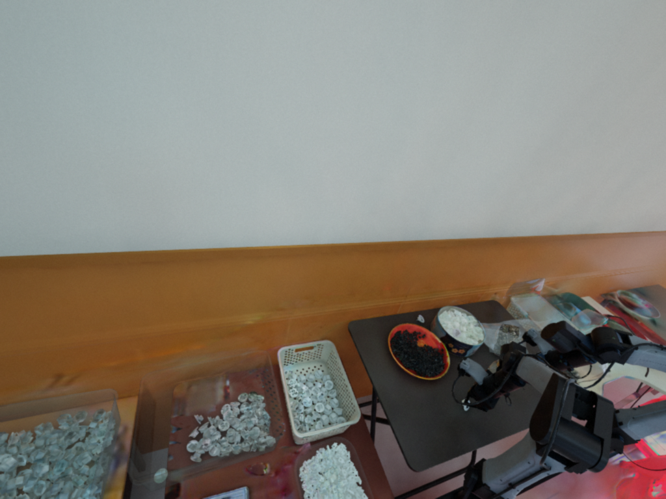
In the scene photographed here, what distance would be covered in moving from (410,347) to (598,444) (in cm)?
59.6

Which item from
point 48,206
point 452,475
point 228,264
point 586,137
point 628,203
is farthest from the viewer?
point 452,475

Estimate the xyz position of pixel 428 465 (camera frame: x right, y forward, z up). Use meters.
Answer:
(0.257, 0.781, -0.578)

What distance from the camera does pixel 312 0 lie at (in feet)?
1.606

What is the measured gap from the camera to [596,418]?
499 millimetres

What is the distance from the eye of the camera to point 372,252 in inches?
36.60

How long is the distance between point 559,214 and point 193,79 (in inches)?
51.31

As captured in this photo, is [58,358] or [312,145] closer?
[312,145]

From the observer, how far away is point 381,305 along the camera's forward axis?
44.51 inches

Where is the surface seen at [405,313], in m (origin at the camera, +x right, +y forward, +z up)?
(0.301, 1.214, -0.266)

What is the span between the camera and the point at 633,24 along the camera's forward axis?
716mm

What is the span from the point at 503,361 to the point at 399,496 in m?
0.995

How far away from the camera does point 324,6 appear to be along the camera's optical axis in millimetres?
500

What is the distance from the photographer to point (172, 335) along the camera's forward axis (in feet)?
2.865

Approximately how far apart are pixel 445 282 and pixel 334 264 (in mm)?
532

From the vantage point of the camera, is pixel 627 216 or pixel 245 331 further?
pixel 627 216

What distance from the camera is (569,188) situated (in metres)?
1.055
